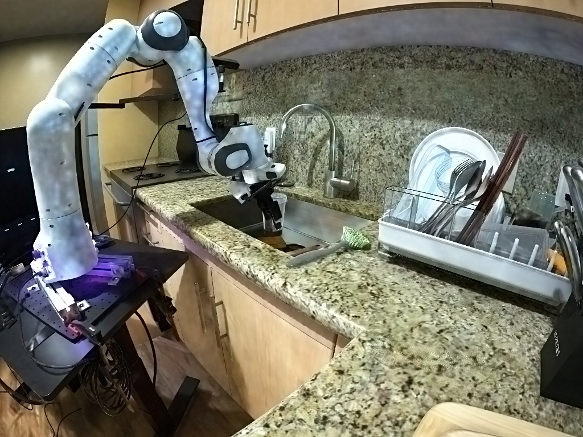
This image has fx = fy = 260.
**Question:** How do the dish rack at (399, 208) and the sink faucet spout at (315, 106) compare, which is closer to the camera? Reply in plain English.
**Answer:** The dish rack is closest.

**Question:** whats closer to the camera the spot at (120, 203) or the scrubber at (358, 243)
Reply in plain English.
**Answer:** Should be the scrubber at (358, 243).

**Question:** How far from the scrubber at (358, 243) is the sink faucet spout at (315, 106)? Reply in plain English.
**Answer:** That's roughly 56.7 cm.

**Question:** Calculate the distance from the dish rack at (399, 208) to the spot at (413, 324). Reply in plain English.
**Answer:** Close to 20.6 cm.

